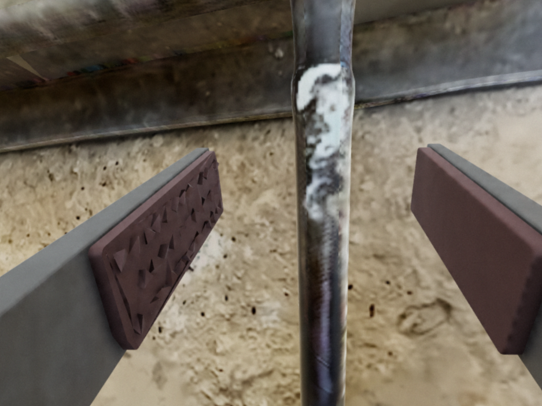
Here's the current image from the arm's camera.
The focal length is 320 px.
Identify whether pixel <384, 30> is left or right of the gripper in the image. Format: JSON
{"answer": "right"}
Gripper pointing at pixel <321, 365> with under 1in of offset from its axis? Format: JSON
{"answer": false}
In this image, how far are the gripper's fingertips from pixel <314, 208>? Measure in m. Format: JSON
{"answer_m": 0.029}
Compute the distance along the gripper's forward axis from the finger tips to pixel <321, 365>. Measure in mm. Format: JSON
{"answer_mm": 10}
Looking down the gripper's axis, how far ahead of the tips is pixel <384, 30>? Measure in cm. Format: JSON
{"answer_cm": 12.8}
